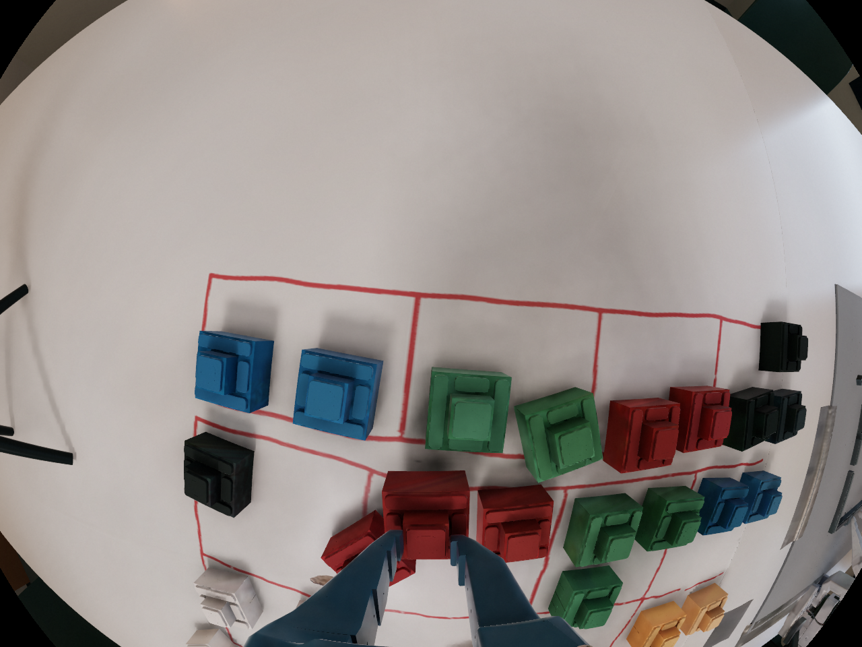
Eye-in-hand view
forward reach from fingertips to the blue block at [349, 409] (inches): 1.0
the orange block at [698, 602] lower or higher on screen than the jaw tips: lower
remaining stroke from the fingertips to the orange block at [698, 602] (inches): 0.8
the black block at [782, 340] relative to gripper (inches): 8.5 right, 2.6 up, 1.1 forward
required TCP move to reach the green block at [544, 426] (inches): 1.7 right, 1.3 up, 1.0 forward
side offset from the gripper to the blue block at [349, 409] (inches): 1.4 left
